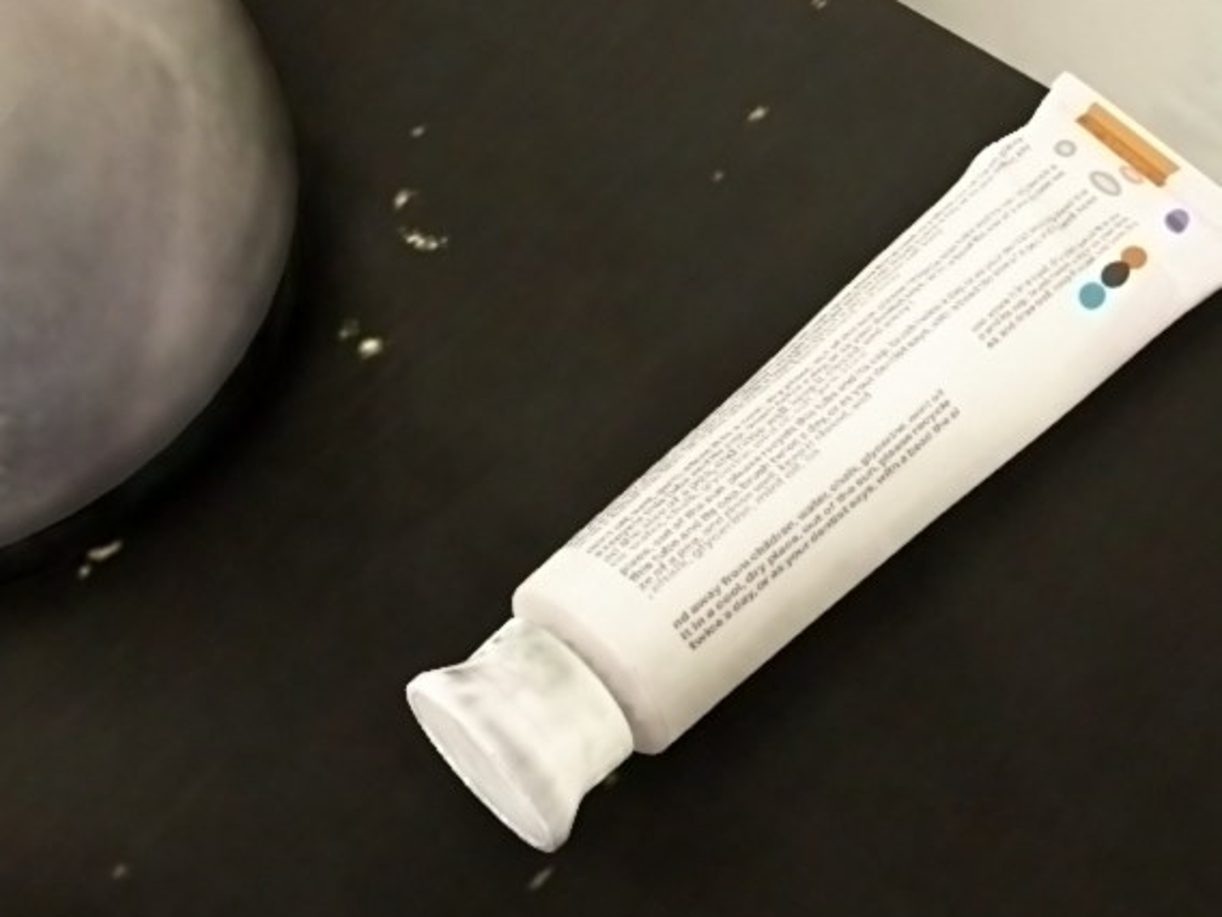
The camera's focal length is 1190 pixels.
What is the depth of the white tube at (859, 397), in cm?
19.6
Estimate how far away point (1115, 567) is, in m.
0.21
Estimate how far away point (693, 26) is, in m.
0.25
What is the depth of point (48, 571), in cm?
20.6
